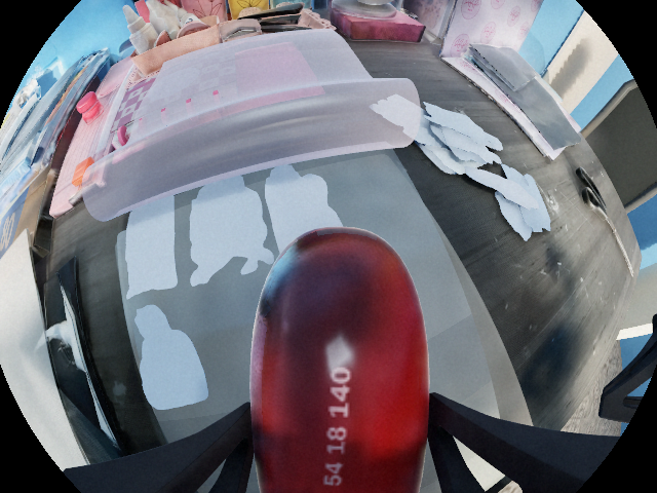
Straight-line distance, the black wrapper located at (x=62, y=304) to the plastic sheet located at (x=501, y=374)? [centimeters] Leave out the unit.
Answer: 34.5
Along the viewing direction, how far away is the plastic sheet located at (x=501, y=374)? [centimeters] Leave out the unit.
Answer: 11.7
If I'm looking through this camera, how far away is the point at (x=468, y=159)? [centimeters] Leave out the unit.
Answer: 17.0
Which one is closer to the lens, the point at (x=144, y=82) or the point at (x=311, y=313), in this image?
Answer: point at (x=311, y=313)
